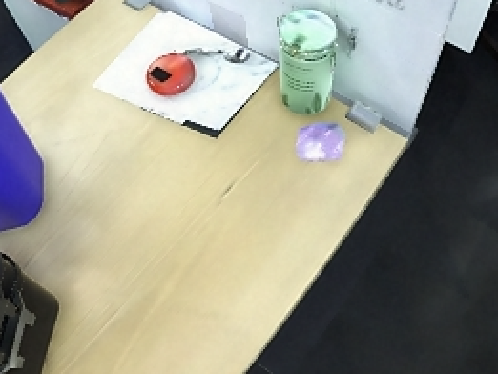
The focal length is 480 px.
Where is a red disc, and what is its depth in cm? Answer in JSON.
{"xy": [178, 75], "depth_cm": 84.3}
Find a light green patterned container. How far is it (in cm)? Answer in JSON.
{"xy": [304, 48], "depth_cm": 66.7}
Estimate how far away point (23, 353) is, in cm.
54.6
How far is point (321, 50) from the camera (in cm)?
67.2
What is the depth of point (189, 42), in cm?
90.8
